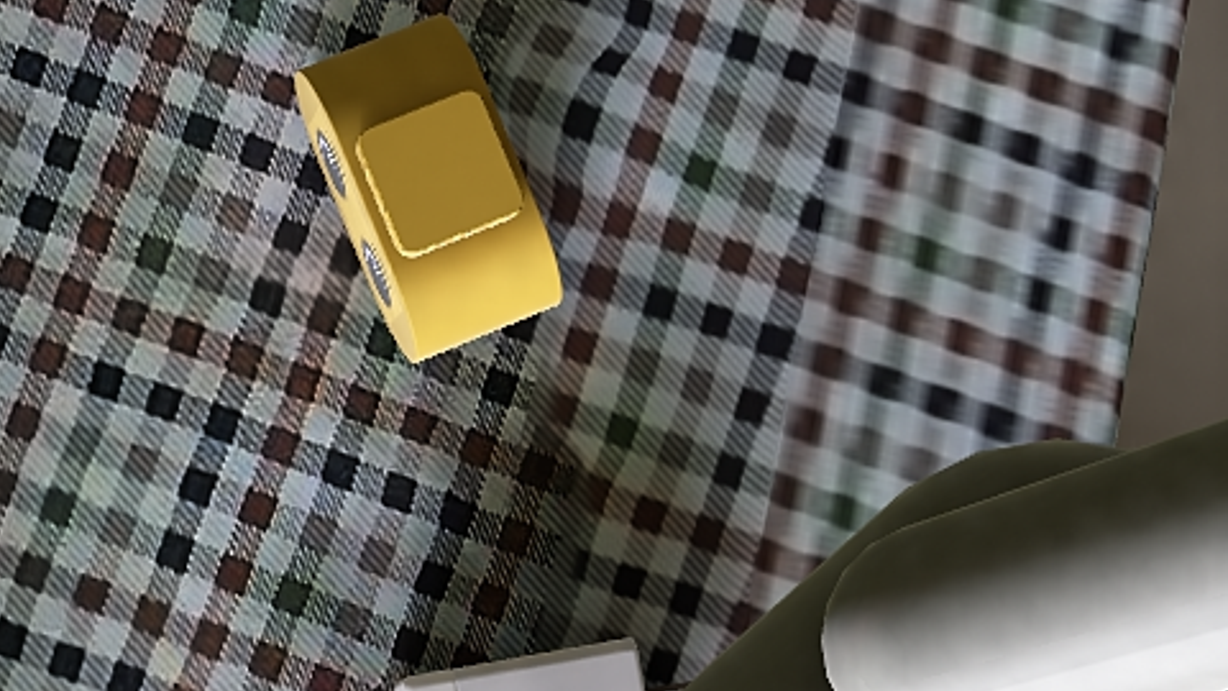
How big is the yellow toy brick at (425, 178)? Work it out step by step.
Real size ~ 6.4 cm
Opposite edges: (368, 41), (489, 332)
Size in pixels = sqrt((489 - 368)**2 + (332 - 41)**2) = 315 px
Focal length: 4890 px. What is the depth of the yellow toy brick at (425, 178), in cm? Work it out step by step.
Distance from the camera = focal length * real size / size in pixels = 4890 * 6.4 / 315 = 99.4 cm
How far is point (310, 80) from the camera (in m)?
0.99
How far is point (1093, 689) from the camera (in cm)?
63.5
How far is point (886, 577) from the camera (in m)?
0.65
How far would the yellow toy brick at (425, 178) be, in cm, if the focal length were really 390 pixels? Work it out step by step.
Distance from the camera = focal length * real size / size in pixels = 390 * 6.4 / 315 = 7.9 cm
